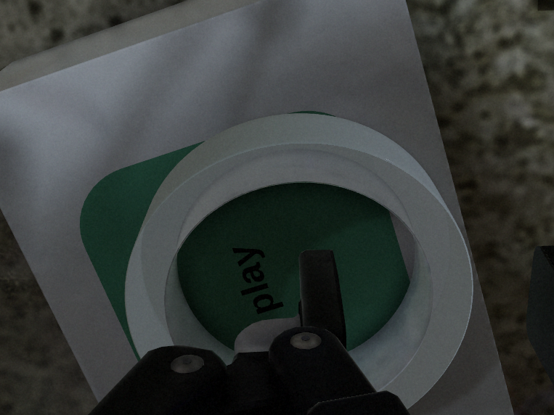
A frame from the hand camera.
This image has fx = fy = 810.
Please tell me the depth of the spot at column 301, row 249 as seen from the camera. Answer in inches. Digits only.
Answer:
10.1
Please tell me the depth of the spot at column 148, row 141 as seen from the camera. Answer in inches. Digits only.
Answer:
9.6
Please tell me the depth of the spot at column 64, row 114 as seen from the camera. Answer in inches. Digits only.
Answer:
9.4
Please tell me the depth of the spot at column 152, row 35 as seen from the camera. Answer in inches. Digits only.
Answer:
9.3
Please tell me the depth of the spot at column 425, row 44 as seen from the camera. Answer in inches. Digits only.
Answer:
11.9
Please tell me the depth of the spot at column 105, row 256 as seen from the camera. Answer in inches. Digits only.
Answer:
10.1
